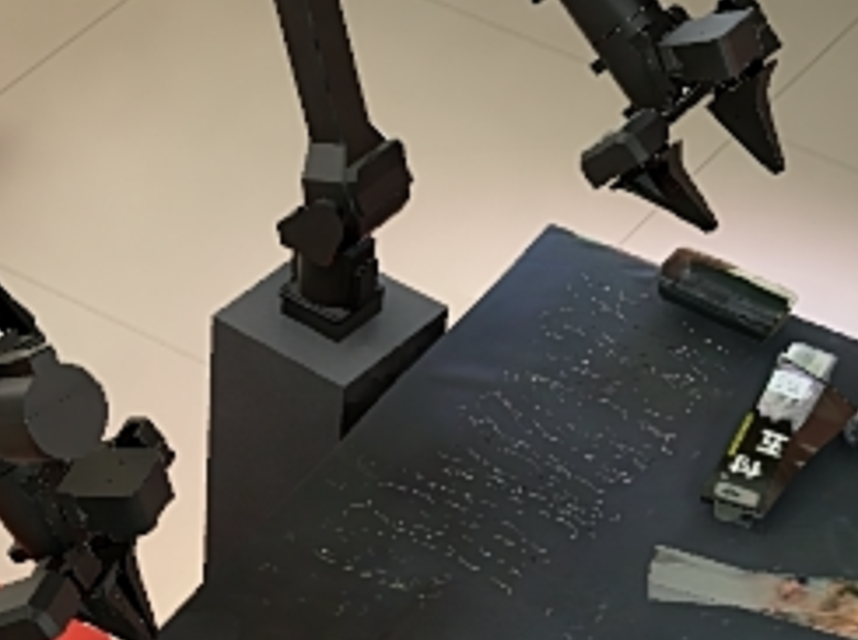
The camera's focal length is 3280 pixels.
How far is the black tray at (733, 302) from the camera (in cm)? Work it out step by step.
True size ~ 11.8 cm
Opposite edges: (660, 265), (784, 320)
Size in pixels = sqrt((784 - 660)**2 + (320 - 265)**2) = 136 px
Distance from the camera = focal length * true size / size in pixels = 3280 * 11.8 / 136 = 284.6 cm
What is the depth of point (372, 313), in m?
2.715
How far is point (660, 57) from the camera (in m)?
2.305
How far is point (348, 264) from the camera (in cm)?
265.1
